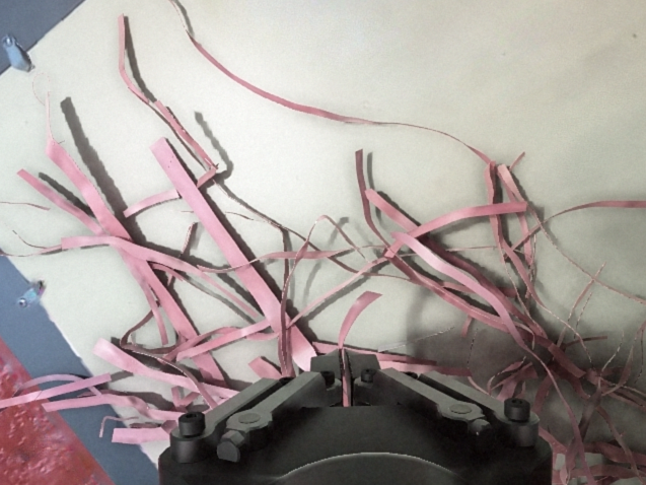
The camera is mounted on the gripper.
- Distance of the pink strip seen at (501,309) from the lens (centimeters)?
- 23.6 centimeters
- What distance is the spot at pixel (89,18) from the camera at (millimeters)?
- 300 millimeters
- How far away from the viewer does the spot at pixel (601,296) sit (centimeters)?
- 27.9 centimeters
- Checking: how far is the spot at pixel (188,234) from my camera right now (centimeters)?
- 31.0 centimeters
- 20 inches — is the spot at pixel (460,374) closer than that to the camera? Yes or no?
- yes
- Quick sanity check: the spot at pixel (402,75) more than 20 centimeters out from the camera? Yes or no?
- yes
